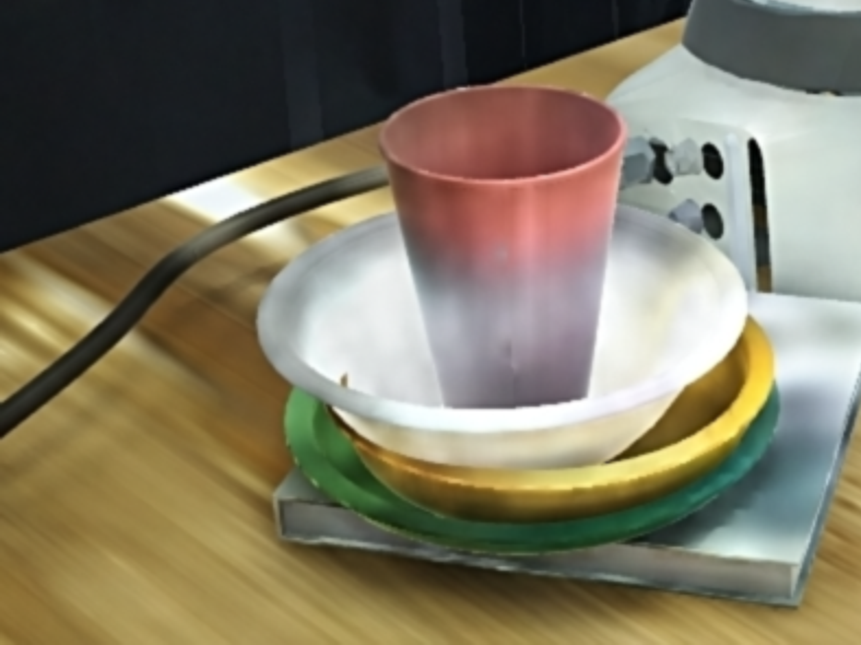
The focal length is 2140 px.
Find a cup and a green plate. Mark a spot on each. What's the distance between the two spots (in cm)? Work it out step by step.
Cup: pixel (499, 298), depth ≈ 74.5 cm
Green plate: pixel (348, 477), depth ≈ 79.7 cm
Offset in the image plane ≈ 9.1 cm
Depth offset = 79.7 − 74.5 = 5.2 cm
Distance = √(offset in the image plane² + depth offset²) = √(9.1² + 5.2²) = 10.5 cm
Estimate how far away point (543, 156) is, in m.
0.800
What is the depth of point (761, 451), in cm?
78.6
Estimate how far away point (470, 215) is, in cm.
72.6
